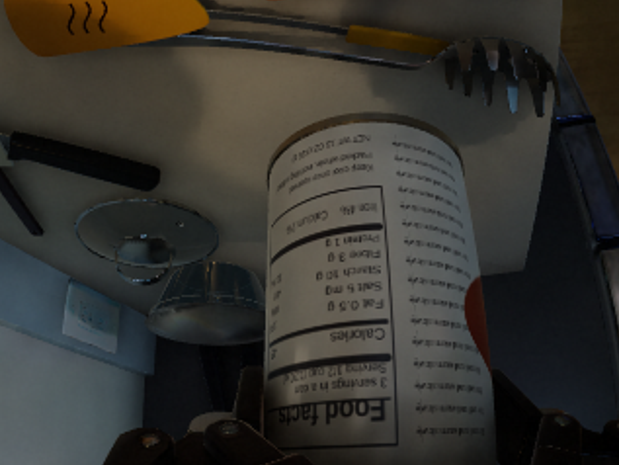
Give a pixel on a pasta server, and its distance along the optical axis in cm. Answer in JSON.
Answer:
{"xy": [489, 57], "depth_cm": 29.6}

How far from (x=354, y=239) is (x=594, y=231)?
2.409 feet

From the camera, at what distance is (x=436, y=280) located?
131mm

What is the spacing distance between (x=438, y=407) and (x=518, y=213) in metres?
0.49

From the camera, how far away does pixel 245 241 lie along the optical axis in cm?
59.4

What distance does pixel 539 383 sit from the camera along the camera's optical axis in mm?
615

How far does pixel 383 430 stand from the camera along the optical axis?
11.0 cm

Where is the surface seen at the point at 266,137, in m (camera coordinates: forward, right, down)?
(0.424, -0.037, -0.083)

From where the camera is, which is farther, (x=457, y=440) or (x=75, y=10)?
(x=75, y=10)

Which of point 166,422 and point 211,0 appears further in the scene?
point 166,422

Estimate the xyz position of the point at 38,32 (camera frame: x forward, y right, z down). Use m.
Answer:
(0.262, -0.166, -0.134)

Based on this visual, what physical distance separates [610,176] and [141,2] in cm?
77.5

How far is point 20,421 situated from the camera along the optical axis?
20.46 inches

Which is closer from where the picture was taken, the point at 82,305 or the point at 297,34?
the point at 297,34

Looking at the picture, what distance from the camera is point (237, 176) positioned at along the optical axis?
18.67 inches

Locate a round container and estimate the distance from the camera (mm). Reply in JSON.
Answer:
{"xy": [200, 276], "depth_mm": 608}

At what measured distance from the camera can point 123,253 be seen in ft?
1.79

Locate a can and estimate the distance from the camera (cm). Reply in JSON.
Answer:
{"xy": [401, 362], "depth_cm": 11.8}

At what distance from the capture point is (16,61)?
310 millimetres

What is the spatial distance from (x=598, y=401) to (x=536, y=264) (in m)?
0.22

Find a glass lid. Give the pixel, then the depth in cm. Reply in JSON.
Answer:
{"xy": [170, 243], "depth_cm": 53.7}
